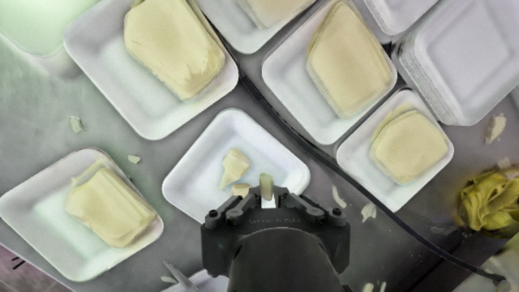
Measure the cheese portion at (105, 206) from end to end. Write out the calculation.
Actual size ≈ 9.0 cm
Edge pixels: (82, 185), (138, 235)
Size in the image = √((138 − 82)² + (235 − 185)²) = 75 px
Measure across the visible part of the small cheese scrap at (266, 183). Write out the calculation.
Actual size ≈ 3.5 cm
Edge pixels: (266, 172), (266, 200)
Size in the image = 200 − 172 = 28 px
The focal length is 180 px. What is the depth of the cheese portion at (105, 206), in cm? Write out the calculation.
Depth = focal length × actual size ÷ size in the image = 180 × 9.0 ÷ 75 = 21.6 cm
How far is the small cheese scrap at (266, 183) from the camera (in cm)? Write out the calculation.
Depth = focal length × actual size ÷ size in the image = 180 × 3.5 ÷ 28 = 22.5 cm
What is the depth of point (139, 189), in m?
0.249
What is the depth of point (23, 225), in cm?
22.4
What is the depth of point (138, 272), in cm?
26.9
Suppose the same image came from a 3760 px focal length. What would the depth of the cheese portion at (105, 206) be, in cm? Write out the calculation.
Depth = focal length × actual size ÷ size in the image = 3760 × 9.0 ÷ 75 = 451.2 cm
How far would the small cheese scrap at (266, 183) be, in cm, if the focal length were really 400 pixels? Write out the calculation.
Depth = focal length × actual size ÷ size in the image = 400 × 3.5 ÷ 28 = 50.0 cm
